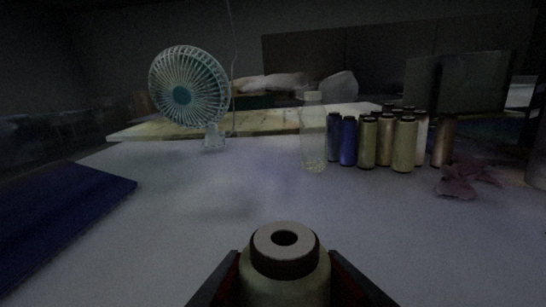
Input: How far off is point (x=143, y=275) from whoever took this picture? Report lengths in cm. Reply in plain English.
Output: The distance from the camera to point (x=143, y=275) is 28.5 cm.
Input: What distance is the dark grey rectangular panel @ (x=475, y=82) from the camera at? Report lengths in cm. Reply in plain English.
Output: The dark grey rectangular panel @ (x=475, y=82) is at a depth of 83.6 cm.
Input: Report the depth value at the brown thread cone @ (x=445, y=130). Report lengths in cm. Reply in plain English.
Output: By my estimate, the brown thread cone @ (x=445, y=130) is 47.7 cm from the camera.
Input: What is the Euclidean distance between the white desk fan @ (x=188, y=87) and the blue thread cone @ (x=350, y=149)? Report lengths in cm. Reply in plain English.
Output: From the white desk fan @ (x=188, y=87) to the blue thread cone @ (x=350, y=149) it is 44.1 cm.
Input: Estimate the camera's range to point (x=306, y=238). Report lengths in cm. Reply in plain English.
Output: The distance from the camera to point (x=306, y=238) is 8.5 cm.
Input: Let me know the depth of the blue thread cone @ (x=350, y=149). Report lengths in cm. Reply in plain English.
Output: Relative to the camera, the blue thread cone @ (x=350, y=149) sits at a depth of 53.6 cm.
